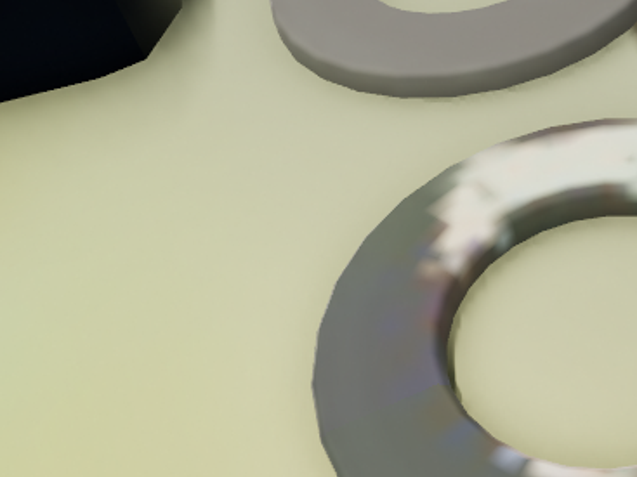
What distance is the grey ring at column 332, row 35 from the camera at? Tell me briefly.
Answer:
13.3 cm.
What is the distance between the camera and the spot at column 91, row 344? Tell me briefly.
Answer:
The depth is 11.2 cm.
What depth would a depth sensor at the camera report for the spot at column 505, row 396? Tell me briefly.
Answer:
Roughly 9.0 cm.
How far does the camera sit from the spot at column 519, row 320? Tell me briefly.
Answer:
The depth is 9.6 cm.
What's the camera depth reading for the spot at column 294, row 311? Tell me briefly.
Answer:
Around 10.6 cm.
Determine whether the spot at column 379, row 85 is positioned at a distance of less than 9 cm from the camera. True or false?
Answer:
false
